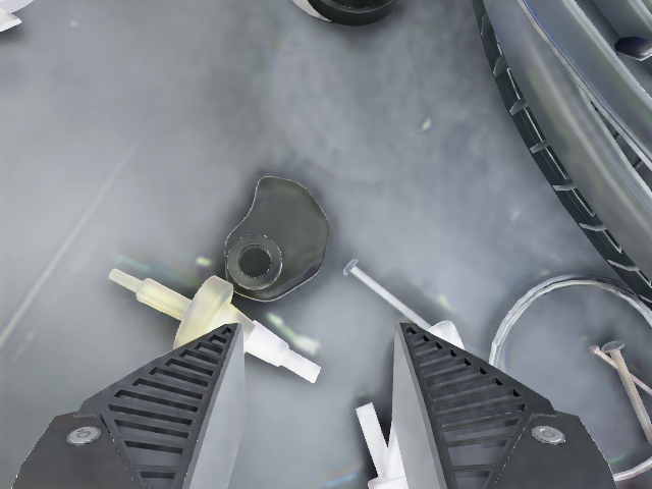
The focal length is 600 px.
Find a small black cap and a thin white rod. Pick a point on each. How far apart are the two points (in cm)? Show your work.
Small black cap: pixel (269, 231), depth ≈ 21.0 cm
Thin white rod: pixel (366, 279), depth ≈ 21.4 cm
Offset in the image plane ≈ 3.8 cm
Depth offset = 21.4 − 21.0 = 0.4 cm
Distance = √(offset in the image plane² + depth offset²) = √(3.8² + 0.4²) = 3.8 cm
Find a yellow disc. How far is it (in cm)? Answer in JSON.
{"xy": [201, 312], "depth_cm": 18.6}
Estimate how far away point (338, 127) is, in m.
0.228
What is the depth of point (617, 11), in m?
0.117
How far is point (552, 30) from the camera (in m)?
0.117
